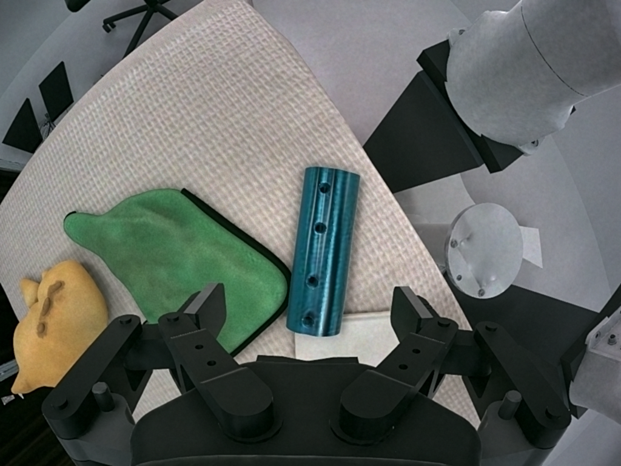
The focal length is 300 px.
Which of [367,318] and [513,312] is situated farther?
[513,312]

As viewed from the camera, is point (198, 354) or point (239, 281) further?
point (239, 281)

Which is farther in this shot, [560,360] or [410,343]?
[560,360]

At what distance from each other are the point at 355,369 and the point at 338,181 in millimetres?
234

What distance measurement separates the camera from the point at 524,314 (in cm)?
51.4

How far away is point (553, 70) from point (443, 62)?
154 millimetres

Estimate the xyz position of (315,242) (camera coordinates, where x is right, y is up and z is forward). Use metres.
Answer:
(0.004, -0.009, 0.296)

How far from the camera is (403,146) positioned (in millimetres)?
499

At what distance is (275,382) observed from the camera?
73 millimetres

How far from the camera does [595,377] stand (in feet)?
0.892

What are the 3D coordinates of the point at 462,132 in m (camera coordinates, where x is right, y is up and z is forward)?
(0.187, 0.123, 0.321)

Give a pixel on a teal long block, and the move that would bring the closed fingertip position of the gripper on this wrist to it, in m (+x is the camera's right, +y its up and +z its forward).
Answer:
(321, 222), offset (0.012, 0.044, 0.144)

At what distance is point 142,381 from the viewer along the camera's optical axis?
0.090m

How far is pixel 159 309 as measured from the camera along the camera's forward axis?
0.309 meters

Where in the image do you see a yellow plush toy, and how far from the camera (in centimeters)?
(65, 324), 25.2 centimeters

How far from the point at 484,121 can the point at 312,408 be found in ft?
1.086

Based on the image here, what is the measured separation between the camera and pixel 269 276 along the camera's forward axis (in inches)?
12.10

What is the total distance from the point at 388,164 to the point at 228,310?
47.3 cm

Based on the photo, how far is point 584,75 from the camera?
0.450 ft
